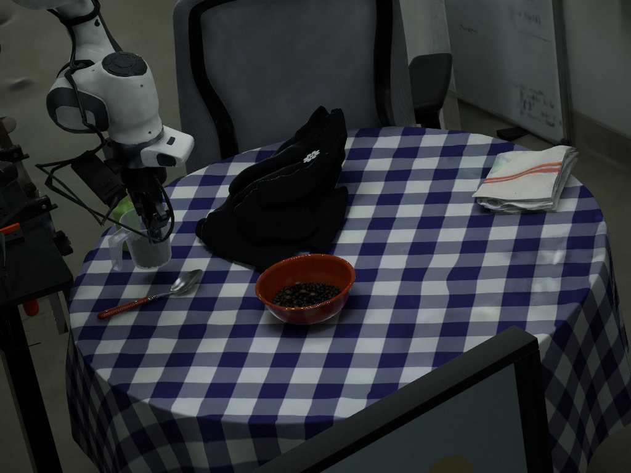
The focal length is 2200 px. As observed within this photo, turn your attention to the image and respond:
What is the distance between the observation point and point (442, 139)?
13.179 feet

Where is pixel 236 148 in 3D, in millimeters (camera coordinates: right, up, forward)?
(-148, 165, 4111)

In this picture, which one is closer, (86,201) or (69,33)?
(69,33)

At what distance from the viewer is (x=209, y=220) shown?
3.831 m

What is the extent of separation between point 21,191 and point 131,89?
0.436 meters

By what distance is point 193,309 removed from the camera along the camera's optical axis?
11.993ft

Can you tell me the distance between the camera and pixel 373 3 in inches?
160.50

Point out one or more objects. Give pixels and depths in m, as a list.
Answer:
- red bowl [273, 281]: 3.621 m
- white towel [532, 181]: 3.769 m

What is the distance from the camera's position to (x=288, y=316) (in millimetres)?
3528

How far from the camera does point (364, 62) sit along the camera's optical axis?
4146 mm

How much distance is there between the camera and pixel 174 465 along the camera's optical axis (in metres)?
3.482

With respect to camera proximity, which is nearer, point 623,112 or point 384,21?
point 384,21

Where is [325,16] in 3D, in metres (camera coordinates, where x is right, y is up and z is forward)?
(0.017, 0.402, 4.027)

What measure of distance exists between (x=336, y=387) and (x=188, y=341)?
30.2 cm

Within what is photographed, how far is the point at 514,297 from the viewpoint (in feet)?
11.604

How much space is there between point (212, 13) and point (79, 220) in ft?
5.462

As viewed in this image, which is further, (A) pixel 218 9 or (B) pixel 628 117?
(B) pixel 628 117

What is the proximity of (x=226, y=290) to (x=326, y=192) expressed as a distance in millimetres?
285
